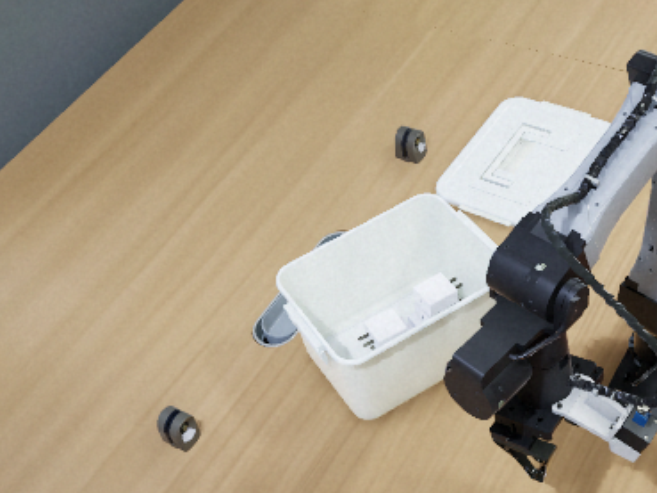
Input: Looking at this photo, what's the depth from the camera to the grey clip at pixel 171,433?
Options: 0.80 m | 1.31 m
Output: 1.31 m
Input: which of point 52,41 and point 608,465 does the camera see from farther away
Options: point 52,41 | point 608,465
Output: point 52,41
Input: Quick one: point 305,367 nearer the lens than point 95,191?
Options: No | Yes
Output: Yes
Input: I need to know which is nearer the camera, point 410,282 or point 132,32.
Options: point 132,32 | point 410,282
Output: point 410,282
